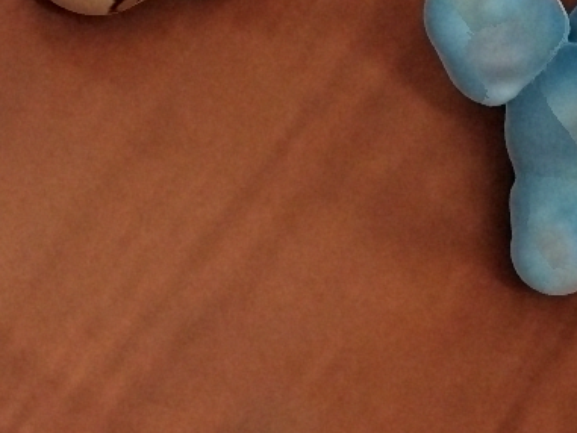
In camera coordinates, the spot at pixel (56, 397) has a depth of 30.8 centimeters.
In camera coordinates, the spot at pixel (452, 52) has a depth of 31.2 centimeters.
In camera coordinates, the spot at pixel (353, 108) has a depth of 33.9 centimeters.
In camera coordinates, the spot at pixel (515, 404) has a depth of 31.5 centimeters.
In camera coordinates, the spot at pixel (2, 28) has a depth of 33.9 centimeters.
